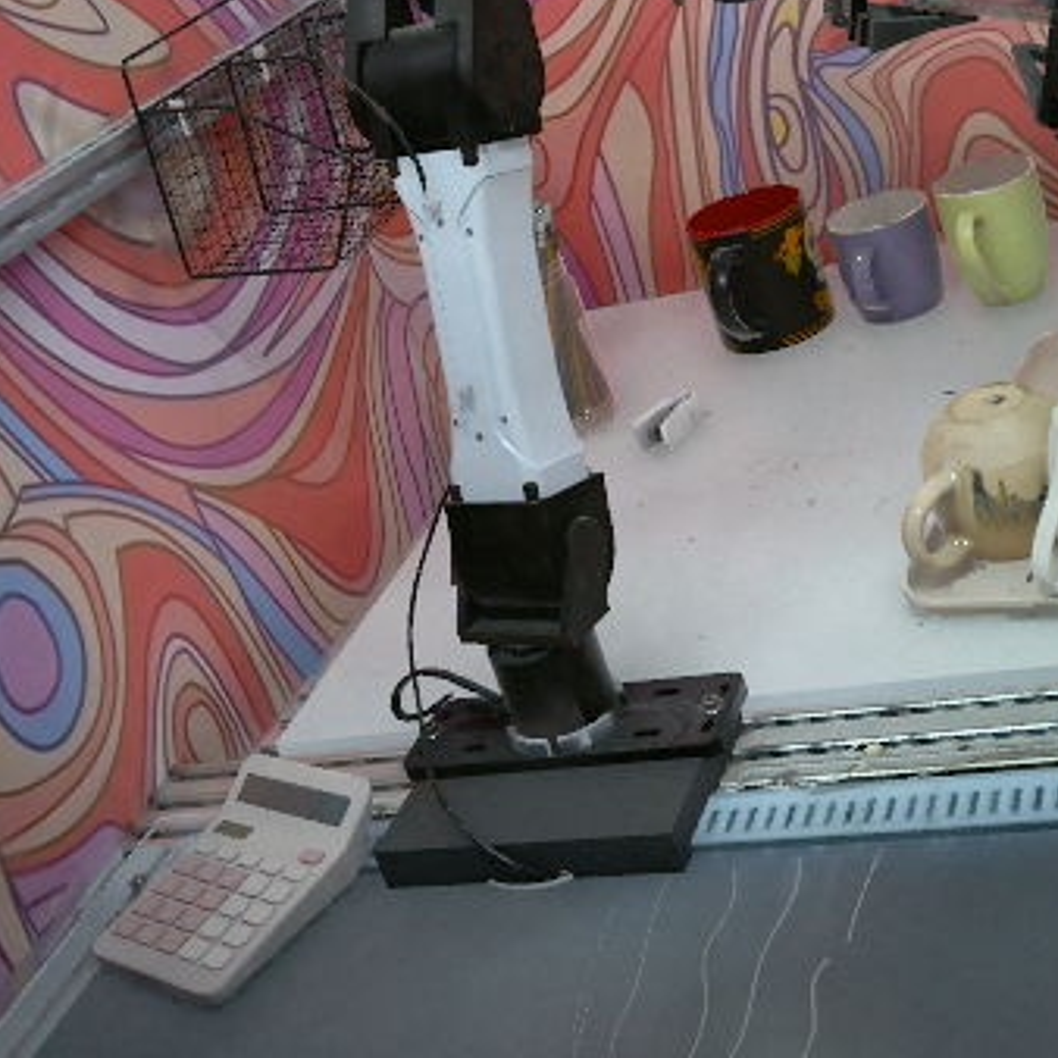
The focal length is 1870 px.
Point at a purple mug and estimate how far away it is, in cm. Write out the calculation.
Pixel: (865, 239)
Edge pixels: (839, 271), (938, 244)
Apparent size = √((938 − 839)² + (271 − 244)²) = 103 px
Physical size ≈ 8.3 cm
Depth = focal length × physical size ÷ apparent size = 1870 × 8.3 ÷ 103 = 150.7 cm
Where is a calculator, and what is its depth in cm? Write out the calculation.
Pixel: (261, 862)
Edge pixels: (157, 988), (337, 773)
Apparent size = √((337 − 157)² + (988 − 773)²) = 280 px
Physical size ≈ 15.3 cm
Depth = focal length × physical size ÷ apparent size = 1870 × 15.3 ÷ 280 = 102.2 cm
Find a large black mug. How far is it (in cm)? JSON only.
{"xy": [774, 248], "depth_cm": 153.6}
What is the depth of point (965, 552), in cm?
113.6
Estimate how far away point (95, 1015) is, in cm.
102.3
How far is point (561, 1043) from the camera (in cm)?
88.7
